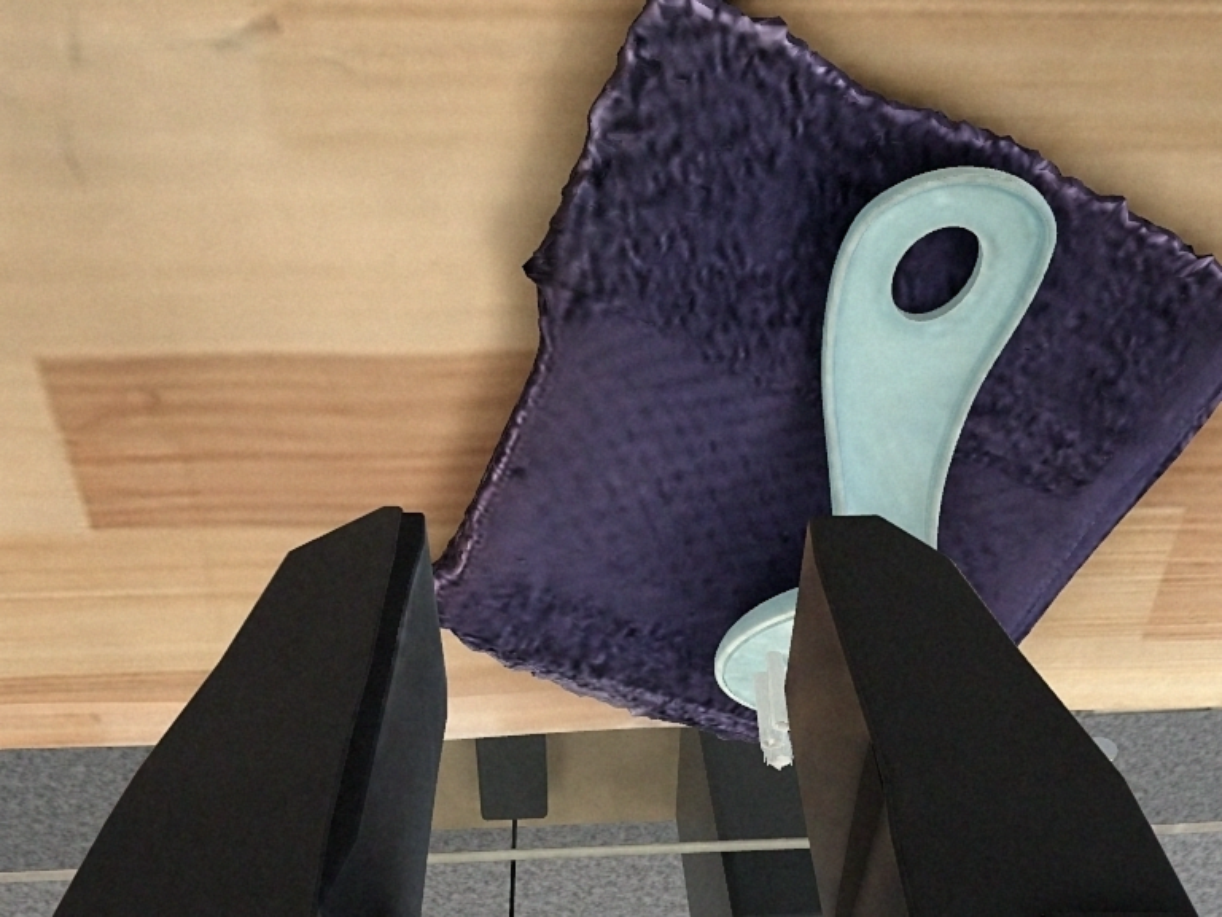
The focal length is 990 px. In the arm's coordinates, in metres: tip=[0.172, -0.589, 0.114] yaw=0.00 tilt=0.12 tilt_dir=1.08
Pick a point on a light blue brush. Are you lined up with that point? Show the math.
Light blue brush: at (882, 468)
Spot straight below the gripper: (599, 375)
Offset right in the picture ≈ 0.041 m
Offset up in the picture ≈ -0.012 m
Picture right, in the arm's axes = (cos(yaw), sin(yaw)) = (cos(0.00), sin(0.00)) = (1.000, 0.000)
Picture up, in the arm's axes = (-sin(yaw), cos(yaw)) = (0.000, 1.000)
Move = offset right * picture right + offset up * picture up = 0.041 * (1.000, 0.000) + (-0.012) * (0.000, 1.000) = (0.041, -0.012) m
Target = tip + move = (0.172, -0.589) + (0.041, -0.012) = (0.213, -0.601) m
Distance to move = sqrt(0.041^2 + (-0.012)^2) = 0.043 m
Lined up (within 0.02 m)? 0.043 >= 0.02, so no
